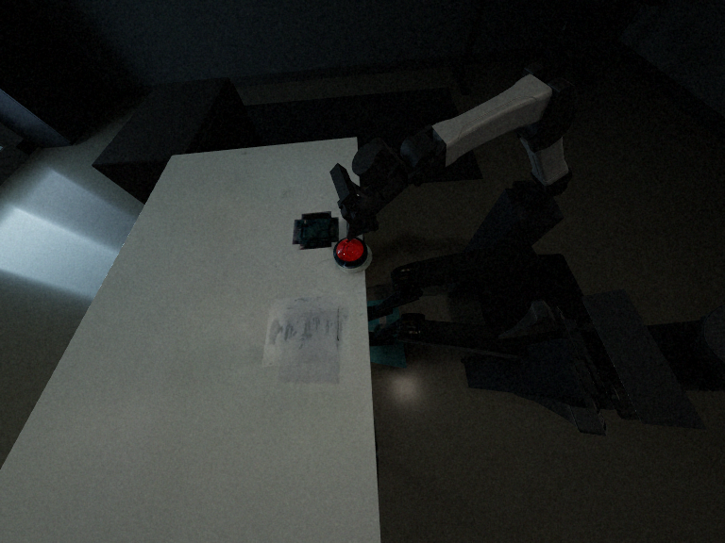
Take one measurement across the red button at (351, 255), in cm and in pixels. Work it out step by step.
Real span ≈ 11.4 cm
Edges: (333, 255), (371, 255)
Span in pixels = 371 - 333 = 38 px
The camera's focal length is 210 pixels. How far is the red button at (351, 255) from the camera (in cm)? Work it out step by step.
Distance from the camera = focal length * real span / span in pixels = 210 * 11.4 / 38 = 63.0 cm
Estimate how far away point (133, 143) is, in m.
1.136
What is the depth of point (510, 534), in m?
0.877
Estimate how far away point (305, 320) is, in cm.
58.0
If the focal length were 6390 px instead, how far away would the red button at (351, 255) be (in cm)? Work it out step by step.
Distance from the camera = focal length * real span / span in pixels = 6390 * 11.4 / 38 = 1917.0 cm
